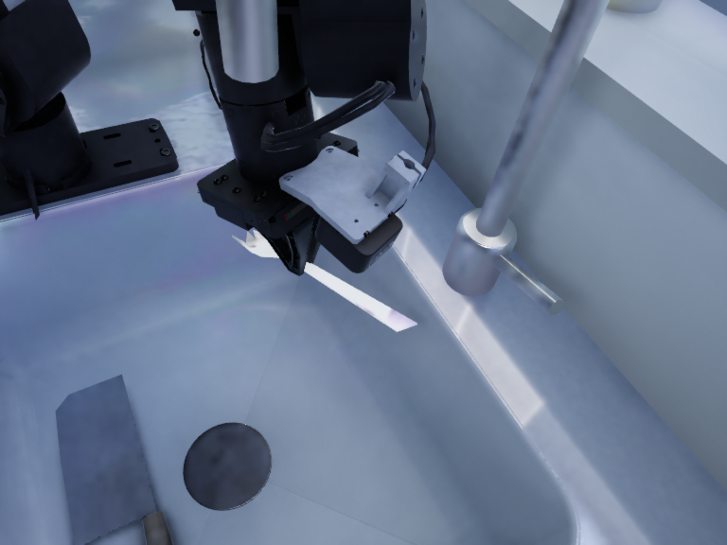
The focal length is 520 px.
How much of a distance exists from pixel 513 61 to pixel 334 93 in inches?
6.30

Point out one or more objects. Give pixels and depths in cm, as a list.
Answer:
- white fork (354, 296): 40.5 cm
- knife (84, 426): 48.3 cm

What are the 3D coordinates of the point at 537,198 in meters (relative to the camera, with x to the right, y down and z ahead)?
(0.135, -0.058, 0.401)

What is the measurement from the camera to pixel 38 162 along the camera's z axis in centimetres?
40.0

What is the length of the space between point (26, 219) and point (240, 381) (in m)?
0.241

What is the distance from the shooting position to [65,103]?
1.318 feet

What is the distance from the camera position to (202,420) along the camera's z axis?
502mm

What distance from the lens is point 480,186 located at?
1.507 ft

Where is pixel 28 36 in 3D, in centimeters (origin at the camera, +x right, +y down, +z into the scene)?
(-21.2, -14.9, 32.7)

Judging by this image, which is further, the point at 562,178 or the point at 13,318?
the point at 13,318

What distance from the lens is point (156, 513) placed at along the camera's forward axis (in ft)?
1.424

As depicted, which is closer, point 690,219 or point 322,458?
point 690,219

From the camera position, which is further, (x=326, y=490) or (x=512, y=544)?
(x=326, y=490)

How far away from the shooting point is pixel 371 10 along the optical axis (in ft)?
0.845

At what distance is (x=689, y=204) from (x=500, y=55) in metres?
0.175

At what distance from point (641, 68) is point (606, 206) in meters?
0.086

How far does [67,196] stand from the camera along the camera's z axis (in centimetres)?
43.0

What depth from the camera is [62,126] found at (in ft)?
1.310
